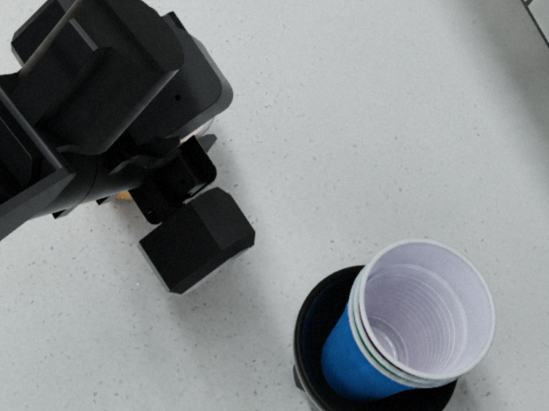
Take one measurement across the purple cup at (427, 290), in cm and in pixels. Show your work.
Physical span ≈ 9.2 cm
Edges: (427, 238), (427, 378)
Apparent span = 378 - 238 = 140 px
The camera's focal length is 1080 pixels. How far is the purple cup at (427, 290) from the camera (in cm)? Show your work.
Depth = focal length * physical span / apparent span = 1080 * 9.2 / 140 = 71.0 cm
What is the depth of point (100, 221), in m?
0.81
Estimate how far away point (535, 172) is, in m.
0.94
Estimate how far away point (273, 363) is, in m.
0.79
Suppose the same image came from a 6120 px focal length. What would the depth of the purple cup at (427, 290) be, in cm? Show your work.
Depth = focal length * physical span / apparent span = 6120 * 9.2 / 140 = 402.2 cm
